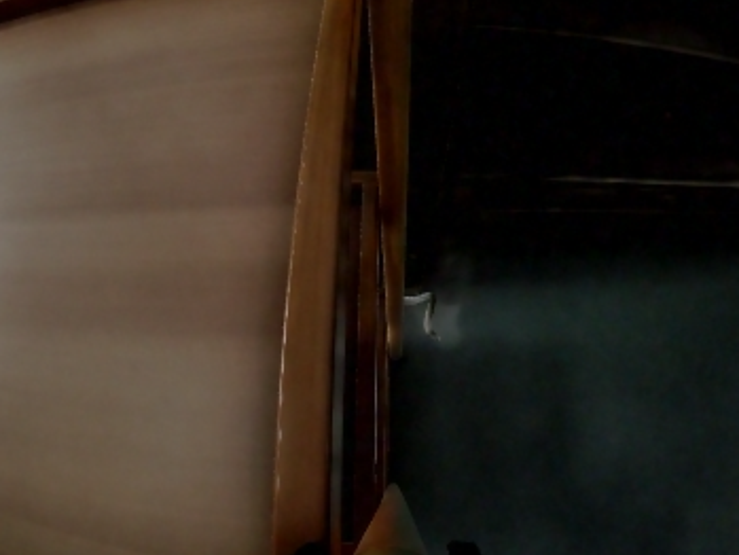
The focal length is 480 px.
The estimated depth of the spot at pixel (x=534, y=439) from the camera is 74.5 cm.
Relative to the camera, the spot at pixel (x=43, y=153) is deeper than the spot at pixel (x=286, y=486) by 6.4 cm.
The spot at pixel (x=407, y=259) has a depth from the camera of 74.9 cm.
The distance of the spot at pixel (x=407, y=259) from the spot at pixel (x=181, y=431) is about 64.6 cm.
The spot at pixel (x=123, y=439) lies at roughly 11.5 cm from the camera.
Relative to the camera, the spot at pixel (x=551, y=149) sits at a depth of 80.9 cm.
